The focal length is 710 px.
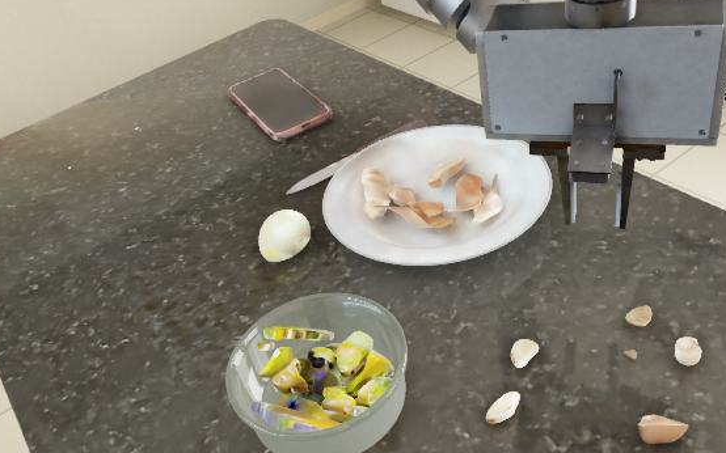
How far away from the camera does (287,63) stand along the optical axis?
1053mm

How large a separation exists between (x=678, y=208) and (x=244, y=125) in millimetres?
538

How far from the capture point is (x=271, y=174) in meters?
0.827

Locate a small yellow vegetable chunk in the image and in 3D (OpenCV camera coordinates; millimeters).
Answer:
[345,405], at (-13, 129, 511)

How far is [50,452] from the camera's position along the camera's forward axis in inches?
22.42

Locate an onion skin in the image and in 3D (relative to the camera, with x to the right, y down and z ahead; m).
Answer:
(435, 219), at (0.071, -0.007, 0.693)

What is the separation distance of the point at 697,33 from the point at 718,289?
0.246 m

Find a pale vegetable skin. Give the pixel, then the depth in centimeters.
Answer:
(496, 203), 68.7 centimeters

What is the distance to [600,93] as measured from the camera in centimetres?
45.9

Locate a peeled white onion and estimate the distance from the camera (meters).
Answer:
[287, 227], 0.688 meters

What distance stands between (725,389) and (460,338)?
0.196m

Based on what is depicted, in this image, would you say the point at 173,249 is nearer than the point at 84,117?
Yes

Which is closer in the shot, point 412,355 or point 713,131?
point 713,131

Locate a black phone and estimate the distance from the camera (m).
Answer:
(270,88), 0.976 m

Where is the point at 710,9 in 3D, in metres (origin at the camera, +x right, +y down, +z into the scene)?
(0.208, -0.129, 0.425)

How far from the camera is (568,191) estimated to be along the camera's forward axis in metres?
0.534

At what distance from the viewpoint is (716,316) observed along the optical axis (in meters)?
0.553

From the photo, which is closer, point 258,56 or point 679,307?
point 679,307

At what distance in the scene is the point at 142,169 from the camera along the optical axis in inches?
35.08

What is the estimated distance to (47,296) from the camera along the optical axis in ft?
2.385

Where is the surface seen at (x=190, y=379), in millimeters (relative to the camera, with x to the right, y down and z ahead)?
(-147, 130, 603)

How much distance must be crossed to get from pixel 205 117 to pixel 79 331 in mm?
389

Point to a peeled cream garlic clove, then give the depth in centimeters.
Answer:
(494, 414), 50.4 centimeters
